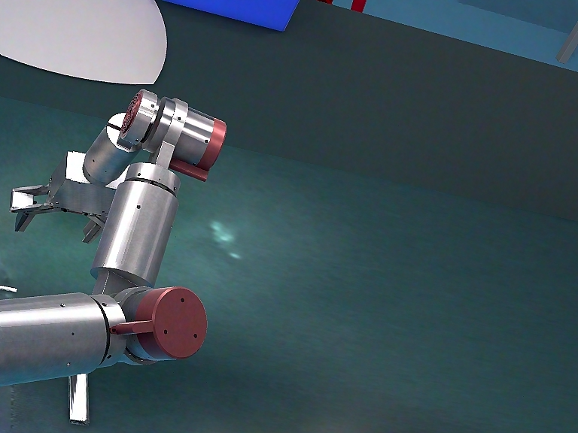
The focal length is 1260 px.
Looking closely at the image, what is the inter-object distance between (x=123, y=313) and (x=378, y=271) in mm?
1097

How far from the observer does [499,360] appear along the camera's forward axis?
2275 mm

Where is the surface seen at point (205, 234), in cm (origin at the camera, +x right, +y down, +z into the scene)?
(-14.6, 3.2, 221.8)

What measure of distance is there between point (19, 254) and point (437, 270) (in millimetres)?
839

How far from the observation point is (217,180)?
7.761 feet

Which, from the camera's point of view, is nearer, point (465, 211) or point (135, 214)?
point (135, 214)

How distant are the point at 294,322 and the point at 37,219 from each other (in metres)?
0.459

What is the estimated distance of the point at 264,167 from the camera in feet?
8.102

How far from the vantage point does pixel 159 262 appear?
1.395m

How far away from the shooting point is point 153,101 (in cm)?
143.3

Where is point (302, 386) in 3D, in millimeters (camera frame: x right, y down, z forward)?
(21, 269, 2004)

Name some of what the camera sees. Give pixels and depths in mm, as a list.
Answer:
- single white strip [80, 381]: 1807 mm

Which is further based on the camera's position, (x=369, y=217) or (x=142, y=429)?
(x=369, y=217)

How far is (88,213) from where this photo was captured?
5.393 feet

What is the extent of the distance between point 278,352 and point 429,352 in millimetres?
311

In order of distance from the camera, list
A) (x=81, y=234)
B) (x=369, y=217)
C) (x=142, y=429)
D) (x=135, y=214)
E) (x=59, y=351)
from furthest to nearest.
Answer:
(x=369, y=217) > (x=81, y=234) > (x=142, y=429) > (x=135, y=214) > (x=59, y=351)

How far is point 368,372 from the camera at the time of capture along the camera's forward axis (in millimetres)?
2098

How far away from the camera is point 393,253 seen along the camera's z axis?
241.1 centimetres
